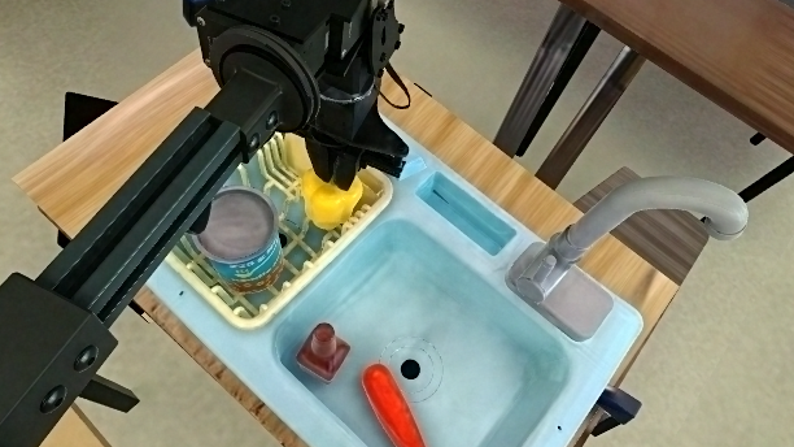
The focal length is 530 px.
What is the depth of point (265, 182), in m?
0.52
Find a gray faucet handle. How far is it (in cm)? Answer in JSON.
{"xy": [531, 289], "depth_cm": 40.4}
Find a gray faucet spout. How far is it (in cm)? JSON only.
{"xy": [632, 194], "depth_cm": 32.5}
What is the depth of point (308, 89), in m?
0.21
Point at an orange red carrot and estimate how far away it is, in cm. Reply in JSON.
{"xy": [375, 385], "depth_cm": 43.6}
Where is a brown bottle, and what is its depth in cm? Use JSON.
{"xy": [328, 346], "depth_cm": 38.0}
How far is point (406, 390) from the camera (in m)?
0.47
